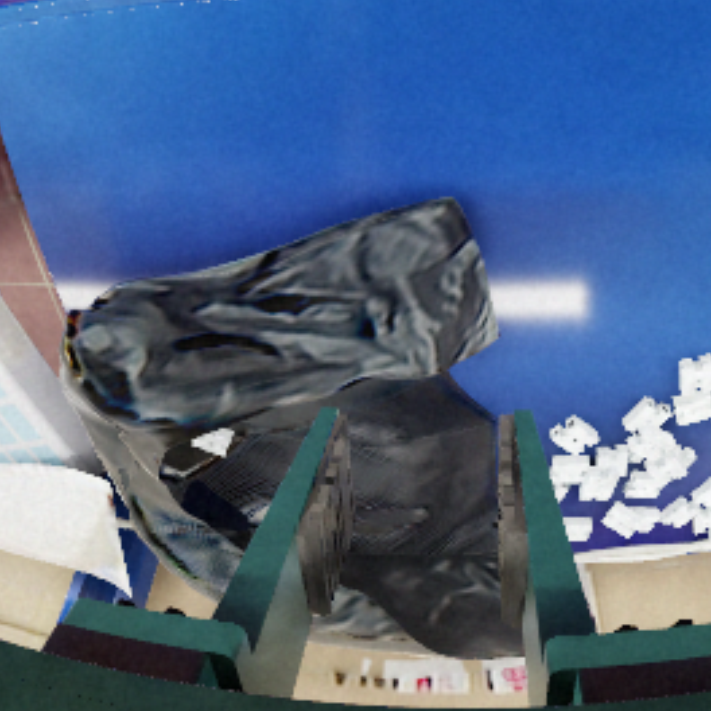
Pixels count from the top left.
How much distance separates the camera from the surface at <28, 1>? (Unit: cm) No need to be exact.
25 centimetres
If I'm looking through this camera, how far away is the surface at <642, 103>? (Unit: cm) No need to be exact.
24 centimetres
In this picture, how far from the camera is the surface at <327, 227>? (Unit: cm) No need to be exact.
30 centimetres
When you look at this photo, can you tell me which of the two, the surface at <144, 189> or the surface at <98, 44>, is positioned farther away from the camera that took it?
the surface at <144, 189>
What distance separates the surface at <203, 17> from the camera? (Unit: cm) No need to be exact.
25 centimetres
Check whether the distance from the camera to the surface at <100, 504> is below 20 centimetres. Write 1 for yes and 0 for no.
0
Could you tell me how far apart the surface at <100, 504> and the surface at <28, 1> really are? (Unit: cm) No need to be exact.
28 centimetres
